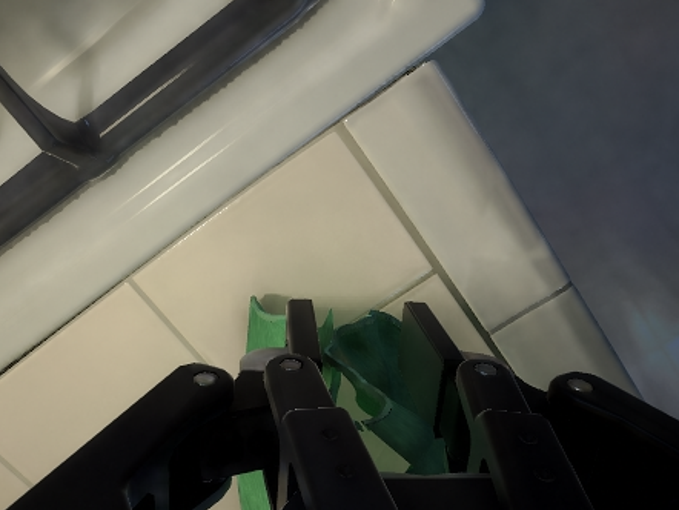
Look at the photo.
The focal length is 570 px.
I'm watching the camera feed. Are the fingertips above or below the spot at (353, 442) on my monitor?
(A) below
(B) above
(B) above
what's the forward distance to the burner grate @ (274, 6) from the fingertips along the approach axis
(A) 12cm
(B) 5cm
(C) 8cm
(C) 8cm
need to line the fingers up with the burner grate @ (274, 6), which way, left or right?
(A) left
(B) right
(A) left
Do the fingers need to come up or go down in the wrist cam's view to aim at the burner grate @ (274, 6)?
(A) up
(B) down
(A) up
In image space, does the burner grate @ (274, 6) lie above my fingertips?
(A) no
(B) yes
(B) yes
